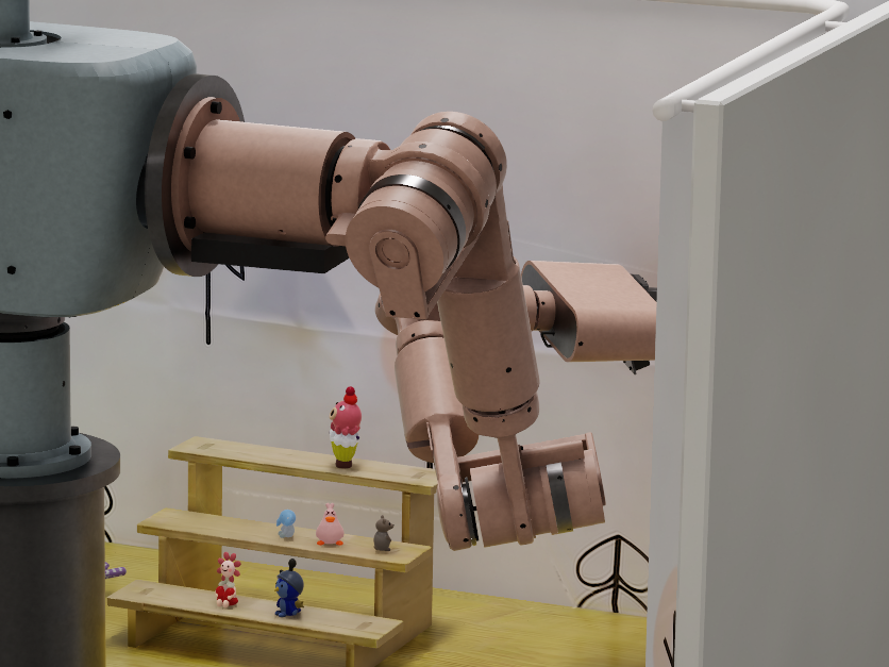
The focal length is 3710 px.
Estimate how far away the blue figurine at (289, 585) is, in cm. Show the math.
Actual size: about 5.6 cm
Edges: (289, 559), (289, 615)
Size in the image = 615 - 559 = 56 px
Depth = focal length * actual size / size in the image = 3710 * 5.6 / 56 = 371.0 cm
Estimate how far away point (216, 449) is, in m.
3.76
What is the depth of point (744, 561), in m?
3.18
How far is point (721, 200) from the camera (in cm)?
299.6
